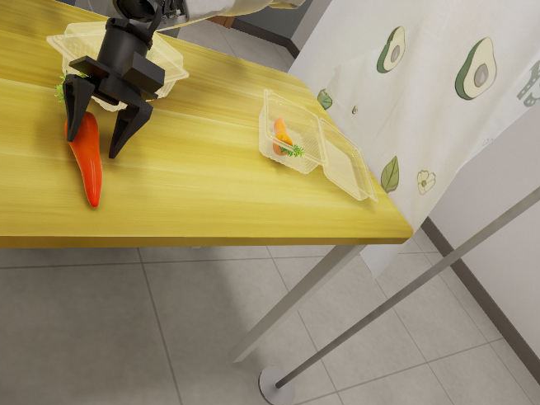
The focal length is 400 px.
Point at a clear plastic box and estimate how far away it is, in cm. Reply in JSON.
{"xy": [337, 146], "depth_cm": 96.1}
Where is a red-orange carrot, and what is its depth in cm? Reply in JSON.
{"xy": [93, 178], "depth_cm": 50.7}
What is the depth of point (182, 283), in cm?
144.9
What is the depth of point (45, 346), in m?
1.096
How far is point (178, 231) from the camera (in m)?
0.553
